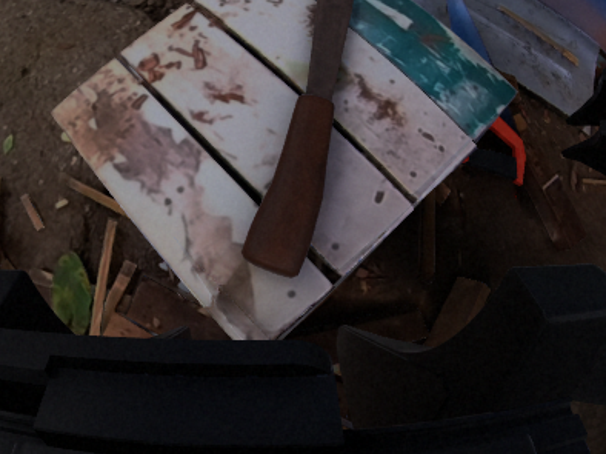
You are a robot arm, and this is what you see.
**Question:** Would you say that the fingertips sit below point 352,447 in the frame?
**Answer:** No.

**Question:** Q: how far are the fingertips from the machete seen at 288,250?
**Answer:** About 12.5 centimetres.

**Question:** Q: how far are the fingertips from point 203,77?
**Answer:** About 25.9 centimetres.

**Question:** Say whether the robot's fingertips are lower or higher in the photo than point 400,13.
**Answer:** Lower.

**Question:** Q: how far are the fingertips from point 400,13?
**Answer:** About 34.2 centimetres.

